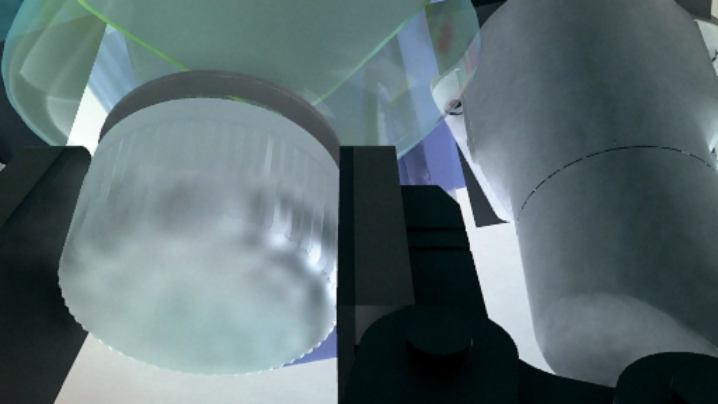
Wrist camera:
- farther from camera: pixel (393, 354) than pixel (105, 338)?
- Nope
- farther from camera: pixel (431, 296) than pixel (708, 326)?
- Nope
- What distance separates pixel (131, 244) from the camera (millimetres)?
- Roughly 88 millimetres from the viewpoint.
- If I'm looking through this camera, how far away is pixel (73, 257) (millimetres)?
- Roughly 89 millimetres from the viewpoint.
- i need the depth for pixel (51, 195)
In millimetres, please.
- About 92 millimetres.
